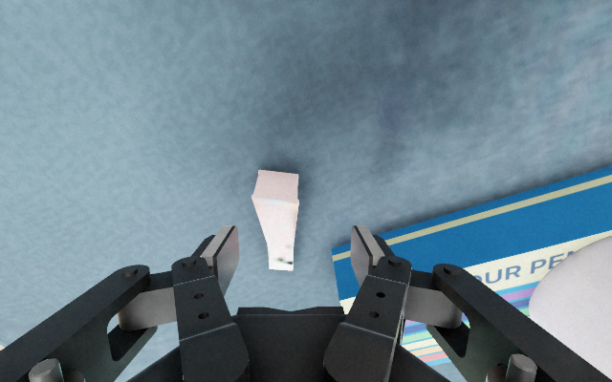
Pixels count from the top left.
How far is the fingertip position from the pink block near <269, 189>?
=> 3.6 centimetres
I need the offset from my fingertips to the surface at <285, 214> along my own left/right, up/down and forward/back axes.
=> left: 0.6 centimetres, up: 0.9 centimetres, forward: 2.1 centimetres
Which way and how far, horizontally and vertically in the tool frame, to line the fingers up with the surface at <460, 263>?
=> right: 9.9 centimetres, down: 2.0 centimetres
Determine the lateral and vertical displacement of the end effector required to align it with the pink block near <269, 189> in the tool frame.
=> left: 1.5 centimetres, up: 2.4 centimetres
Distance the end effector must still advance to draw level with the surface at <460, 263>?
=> 1.5 centimetres
